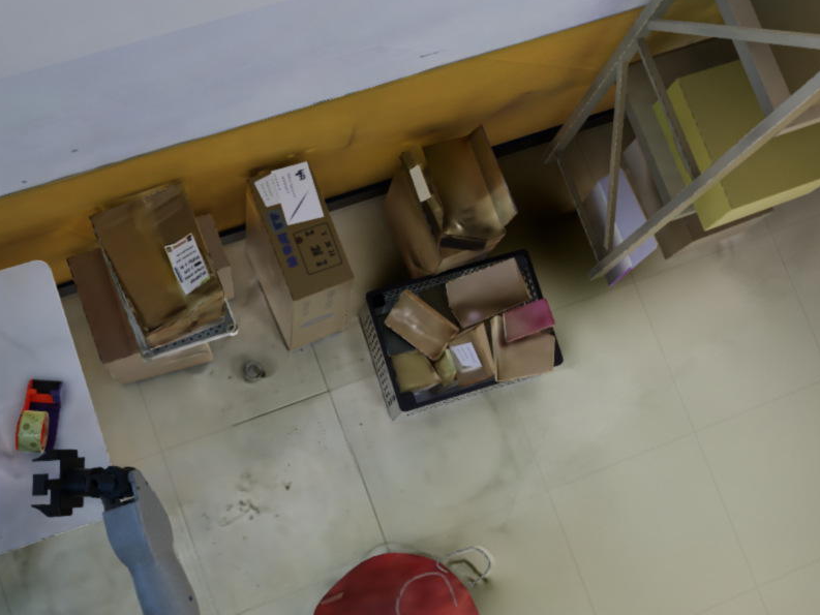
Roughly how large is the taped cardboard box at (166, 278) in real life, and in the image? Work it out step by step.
Physical size: about 34.5 cm
Opposite edges: (136, 200), (188, 336)
Apparent size = sqrt((188 - 136)^2 + (336 - 200)^2) = 146 px
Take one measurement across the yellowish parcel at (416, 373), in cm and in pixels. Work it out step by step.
Physical size: about 11.9 cm
Opposite edges: (410, 351), (421, 390)
Apparent size = sqrt((421 - 410)^2 + (390 - 351)^2) = 41 px
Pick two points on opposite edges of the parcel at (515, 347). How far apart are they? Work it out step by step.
Physical size: about 17.0 cm
Opposite edges: (493, 349), (554, 344)
Apparent size = sqrt((554 - 493)^2 + (349 - 344)^2) = 61 px
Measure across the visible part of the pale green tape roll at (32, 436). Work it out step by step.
Physical size: about 8.8 cm
Opposite edges: (31, 452), (34, 411)
Apparent size = sqrt((34 - 31)^2 + (452 - 411)^2) = 41 px
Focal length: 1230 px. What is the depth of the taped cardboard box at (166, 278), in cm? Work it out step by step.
Distance = focal length * physical size / apparent size = 1230 * 34.5 / 146 = 290.7 cm
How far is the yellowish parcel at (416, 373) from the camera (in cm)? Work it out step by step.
Distance = focal length * physical size / apparent size = 1230 * 11.9 / 41 = 357.0 cm
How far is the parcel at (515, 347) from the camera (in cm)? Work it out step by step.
Distance = focal length * physical size / apparent size = 1230 * 17.0 / 61 = 342.8 cm
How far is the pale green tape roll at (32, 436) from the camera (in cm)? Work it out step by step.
Distance = focal length * physical size / apparent size = 1230 * 8.8 / 41 = 264.0 cm
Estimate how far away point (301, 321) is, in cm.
324.8
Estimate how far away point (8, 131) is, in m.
2.280
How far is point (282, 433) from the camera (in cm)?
355.3
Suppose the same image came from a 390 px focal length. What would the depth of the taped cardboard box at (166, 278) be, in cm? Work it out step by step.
Distance = focal length * physical size / apparent size = 390 * 34.5 / 146 = 92.2 cm
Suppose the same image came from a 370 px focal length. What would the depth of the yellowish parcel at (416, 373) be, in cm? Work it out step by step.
Distance = focal length * physical size / apparent size = 370 * 11.9 / 41 = 107.4 cm
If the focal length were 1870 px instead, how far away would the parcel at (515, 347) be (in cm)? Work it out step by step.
Distance = focal length * physical size / apparent size = 1870 * 17.0 / 61 = 521.1 cm
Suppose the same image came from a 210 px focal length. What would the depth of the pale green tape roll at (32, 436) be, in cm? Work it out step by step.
Distance = focal length * physical size / apparent size = 210 * 8.8 / 41 = 45.1 cm
